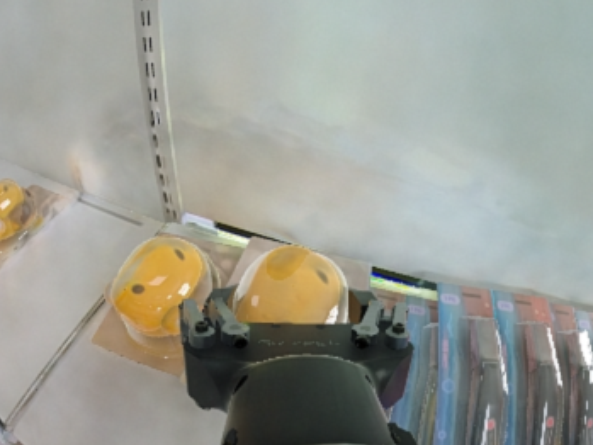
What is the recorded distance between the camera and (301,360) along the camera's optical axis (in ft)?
0.283

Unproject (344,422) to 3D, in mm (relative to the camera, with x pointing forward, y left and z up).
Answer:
(60, -11, -44)

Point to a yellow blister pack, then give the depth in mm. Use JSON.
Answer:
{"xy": [11, 209], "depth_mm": 293}

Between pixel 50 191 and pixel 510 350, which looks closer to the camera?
pixel 510 350

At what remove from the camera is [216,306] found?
139mm

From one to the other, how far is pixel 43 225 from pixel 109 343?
0.757ft

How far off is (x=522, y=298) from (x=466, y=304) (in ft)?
0.230

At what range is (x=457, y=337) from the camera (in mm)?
235

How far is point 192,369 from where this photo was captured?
0.107 meters

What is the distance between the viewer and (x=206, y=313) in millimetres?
156

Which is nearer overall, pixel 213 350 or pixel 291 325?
pixel 213 350

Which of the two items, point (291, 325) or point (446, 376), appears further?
point (446, 376)

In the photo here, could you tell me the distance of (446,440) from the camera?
176 mm

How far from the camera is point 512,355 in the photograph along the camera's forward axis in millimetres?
217

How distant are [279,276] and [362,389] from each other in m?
0.123

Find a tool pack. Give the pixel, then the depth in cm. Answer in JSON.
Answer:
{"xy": [474, 430], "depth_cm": 16.3}

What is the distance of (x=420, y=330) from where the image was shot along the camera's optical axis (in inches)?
10.93

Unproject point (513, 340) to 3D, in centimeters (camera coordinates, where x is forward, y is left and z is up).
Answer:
(22.7, -19.7, -10.7)

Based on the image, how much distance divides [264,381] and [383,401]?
0.053 m
